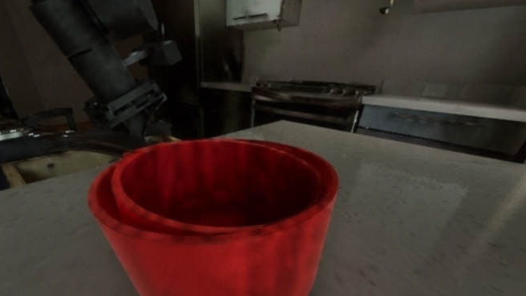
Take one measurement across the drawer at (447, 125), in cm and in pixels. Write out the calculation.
True size ≈ 14.1 cm
Endpoints: (445, 141), (449, 112)
Size in pixels = √((449 − 445)² + (141 − 112)²) = 29 px
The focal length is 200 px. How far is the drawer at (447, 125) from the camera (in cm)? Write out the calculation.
Distance = focal length × true size / size in pixels = 200 × 14.1 / 29 = 97.2 cm
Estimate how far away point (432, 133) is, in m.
1.052
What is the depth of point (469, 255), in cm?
9.0
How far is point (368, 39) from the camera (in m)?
1.564
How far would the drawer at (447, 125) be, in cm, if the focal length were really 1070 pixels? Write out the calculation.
Distance = focal length × true size / size in pixels = 1070 × 14.1 / 29 = 520.2 cm
